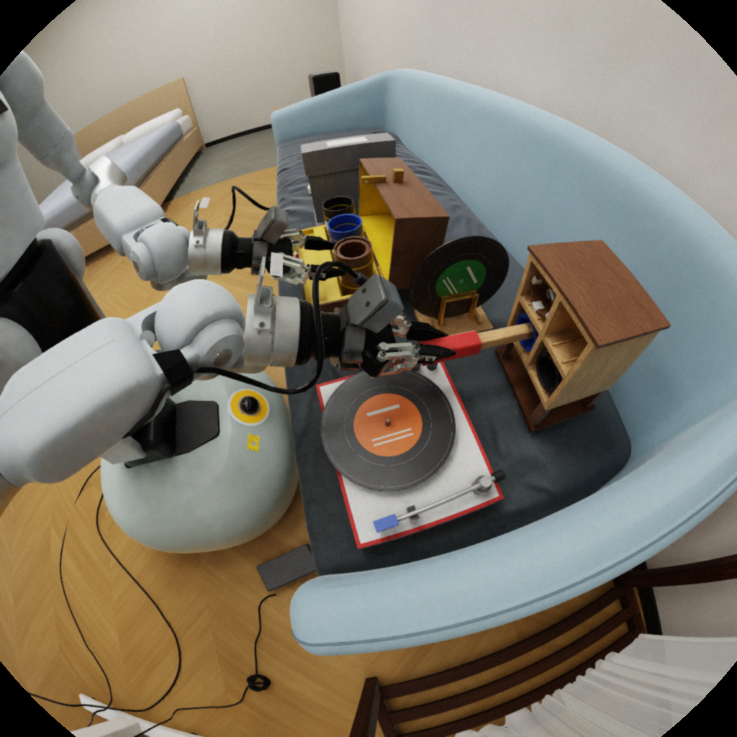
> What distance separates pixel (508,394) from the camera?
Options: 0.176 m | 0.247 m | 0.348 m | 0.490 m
0.490 m
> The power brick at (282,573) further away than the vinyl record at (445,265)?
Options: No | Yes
Yes
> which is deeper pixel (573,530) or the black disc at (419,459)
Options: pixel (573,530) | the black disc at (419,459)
the black disc at (419,459)
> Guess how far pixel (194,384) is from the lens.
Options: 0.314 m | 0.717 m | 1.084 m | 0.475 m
0.717 m
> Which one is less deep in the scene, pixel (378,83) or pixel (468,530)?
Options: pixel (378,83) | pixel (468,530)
pixel (468,530)
